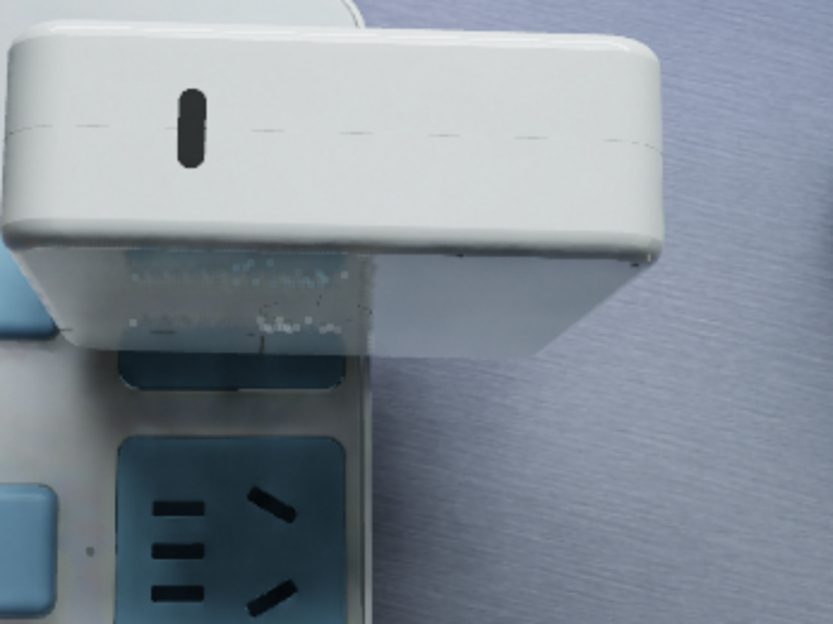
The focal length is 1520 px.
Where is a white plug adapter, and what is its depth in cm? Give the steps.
Position in the image: (522, 198)
Opposite edges: (2, 182), (662, 200)
Size in pixels = √((662 - 2)² + (200 - 182)²) = 660 px
Real size ≈ 7.1 cm
Depth = focal length × real size / size in pixels = 1520 × 7.1 / 660 = 16.4 cm
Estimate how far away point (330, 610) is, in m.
0.229
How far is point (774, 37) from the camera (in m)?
0.278
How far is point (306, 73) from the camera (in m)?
0.163
